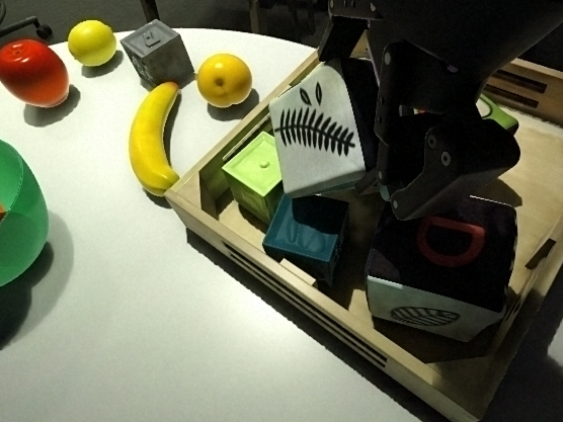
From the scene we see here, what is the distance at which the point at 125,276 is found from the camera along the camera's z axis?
37.3cm

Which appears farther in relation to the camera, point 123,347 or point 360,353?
point 123,347

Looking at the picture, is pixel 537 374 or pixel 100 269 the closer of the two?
pixel 537 374

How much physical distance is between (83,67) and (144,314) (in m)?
0.39

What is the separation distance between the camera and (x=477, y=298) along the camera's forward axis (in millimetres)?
231

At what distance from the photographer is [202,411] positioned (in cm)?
30.1

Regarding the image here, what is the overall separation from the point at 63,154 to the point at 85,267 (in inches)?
6.48

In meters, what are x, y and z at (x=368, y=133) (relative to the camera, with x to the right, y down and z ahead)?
(0.054, -0.049, 0.250)

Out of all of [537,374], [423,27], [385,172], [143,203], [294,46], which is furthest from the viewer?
[294,46]

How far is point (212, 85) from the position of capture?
0.44 m

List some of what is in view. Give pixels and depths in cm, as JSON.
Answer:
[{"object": "grey block", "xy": [162, 56], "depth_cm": 47.9}, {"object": "yellow lemon", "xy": [82, 46], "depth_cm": 51.7}, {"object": "yellow orange fruit", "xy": [216, 84], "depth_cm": 43.6}, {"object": "banana", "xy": [144, 123], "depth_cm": 42.7}, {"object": "red fruit", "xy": [35, 71], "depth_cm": 46.9}]

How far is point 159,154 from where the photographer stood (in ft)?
1.34

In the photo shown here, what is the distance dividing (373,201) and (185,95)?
0.900ft

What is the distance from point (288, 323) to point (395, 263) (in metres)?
0.12

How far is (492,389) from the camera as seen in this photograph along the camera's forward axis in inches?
9.15

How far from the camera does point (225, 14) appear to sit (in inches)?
76.57

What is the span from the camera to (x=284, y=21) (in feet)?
6.05

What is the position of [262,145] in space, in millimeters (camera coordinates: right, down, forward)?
(-17, -59, 362)
